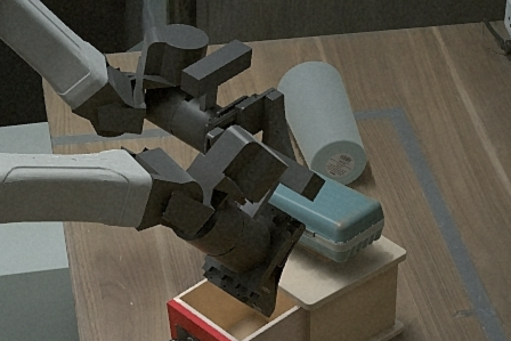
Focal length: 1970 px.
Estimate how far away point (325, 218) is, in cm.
213.4
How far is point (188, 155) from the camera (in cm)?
257.7
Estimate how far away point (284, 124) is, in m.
2.243
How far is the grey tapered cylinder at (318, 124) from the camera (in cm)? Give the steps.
Actual size ≈ 8.1 cm
Edges: (293, 133), (353, 114)
Apparent size = √((353 - 293)² + (133 - 114)²) = 63 px
Distance = focal length × actual size / apparent size = 1970 × 8.1 / 63 = 253.3 cm
